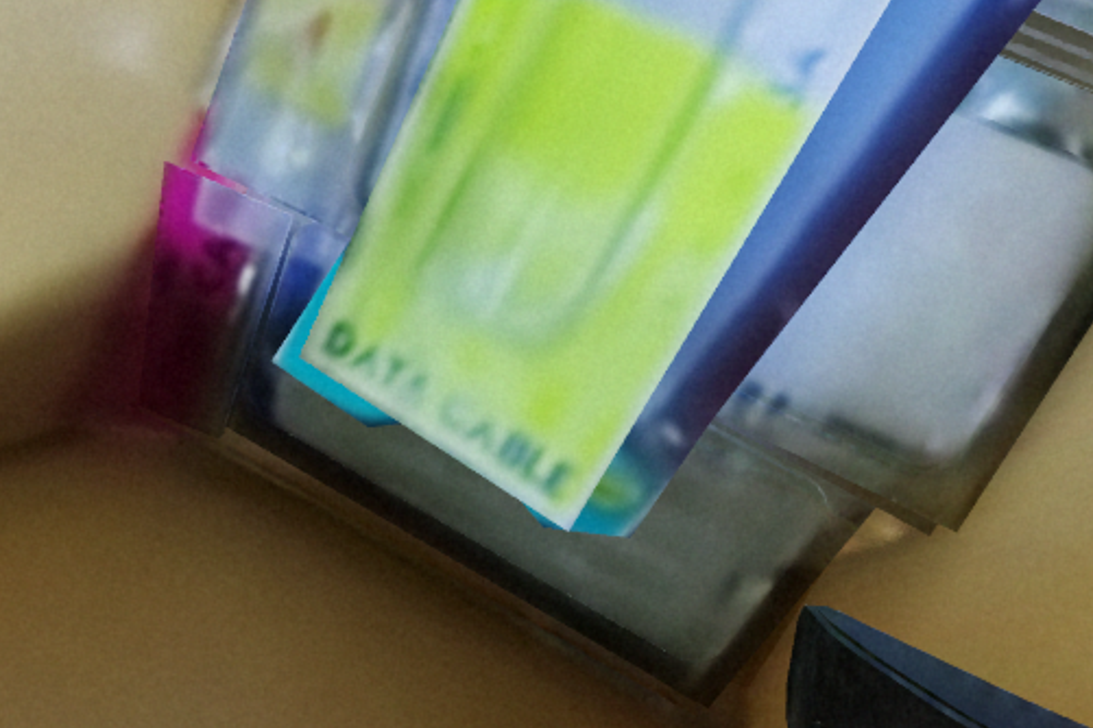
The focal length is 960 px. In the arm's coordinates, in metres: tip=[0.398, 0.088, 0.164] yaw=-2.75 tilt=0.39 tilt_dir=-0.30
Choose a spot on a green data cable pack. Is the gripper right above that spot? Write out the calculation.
Green data cable pack: at (529, 197)
Spot straight below the gripper: (566, 429)
Gap right in the image ~ -0.009 m
Gap up in the image ~ 0.054 m
Image right, in the arm's axes = (cos(yaw), sin(yaw)) = (cos(-2.75), sin(-2.75)) = (-0.924, -0.382)
Image up, in the arm's axes = (-sin(yaw), cos(yaw)) = (0.382, -0.924)
Move = gap right * image right + gap up * image up = -0.009 * (-0.924, -0.382) + 0.054 * (0.382, -0.924) = (0.029, -0.046) m
Target = tip + move = (0.398, 0.088) + (0.029, -0.046) = (0.427, 0.042) m
Length of the move = sqrt(0.029**2 + (-0.046)**2) = 0.054 m
Lined up (within 0.02 m)? 0.054 >= 0.02, so no
